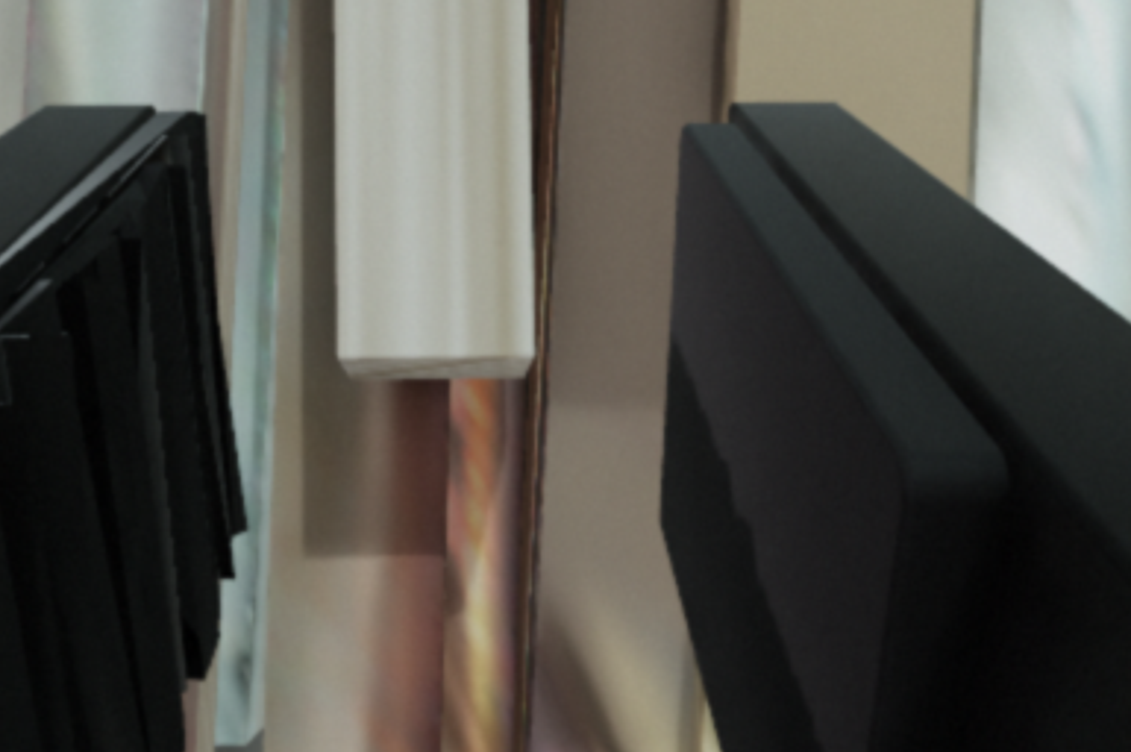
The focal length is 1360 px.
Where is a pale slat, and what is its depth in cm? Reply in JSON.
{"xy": [456, 227], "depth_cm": 15.2}
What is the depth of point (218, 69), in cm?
16.7
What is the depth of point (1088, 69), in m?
0.172
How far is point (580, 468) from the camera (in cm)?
17.4
